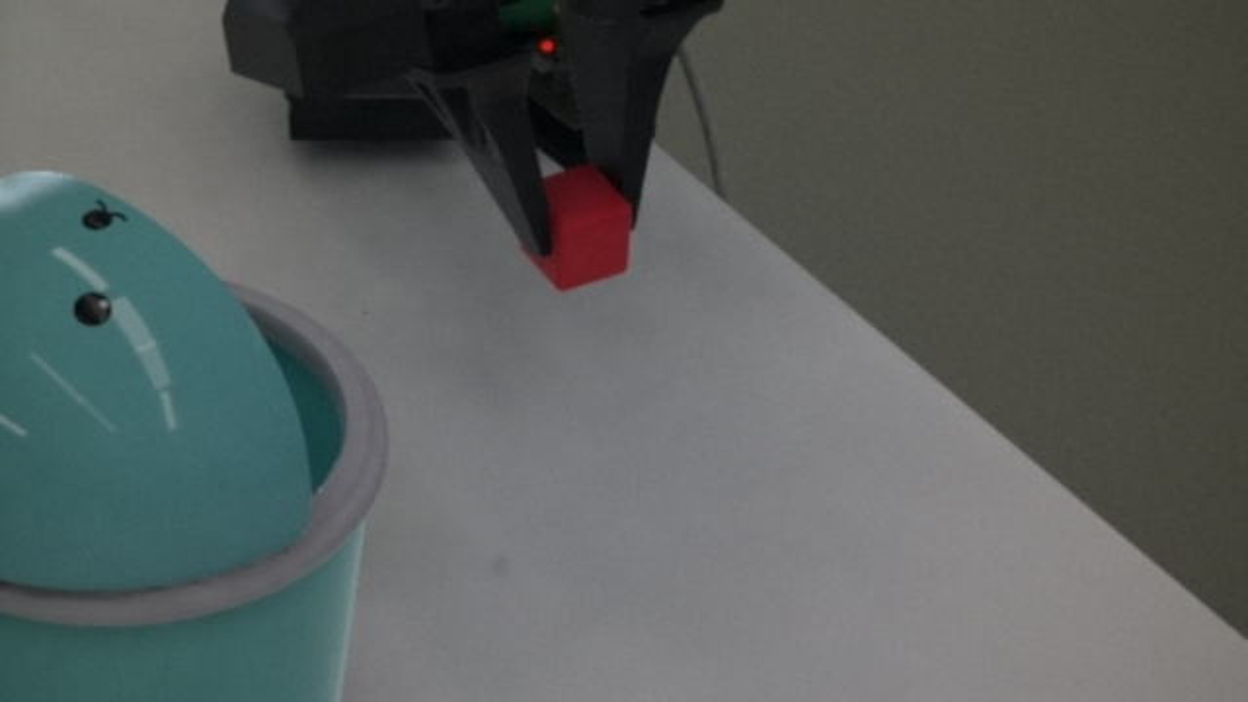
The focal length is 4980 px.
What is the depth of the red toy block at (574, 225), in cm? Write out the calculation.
Physical size ~ 3.5 cm
Opposite edges: (558, 171), (592, 282)
Size in pixels = sqrt((592 - 558)**2 + (282 - 171)**2) = 116 px
Depth = focal length * physical size / size in pixels = 4980 * 3.5 / 116 = 150.3 cm
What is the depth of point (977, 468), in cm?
153.6
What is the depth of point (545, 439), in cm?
153.5
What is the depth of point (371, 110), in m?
1.633
